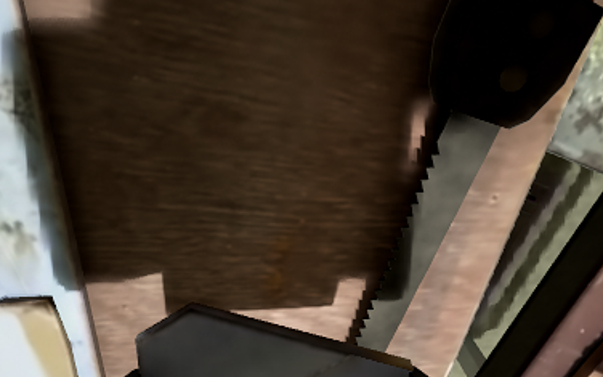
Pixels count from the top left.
Of pixel (475,308) and pixel (114,4), the one nearer the lens is pixel (114,4).
In this image, the depth of pixel (448,36) is roughly 11cm.
The Euclidean distance from pixel (475,308) to the red-handled hand saw located at (510,16) measures 10cm.
The depth of pixel (223,336) is 10cm.
Pixel (544,53) appears at a camera distance of 11cm.
Between pixel (448,36) and pixel (55,87), the distance is 11cm.
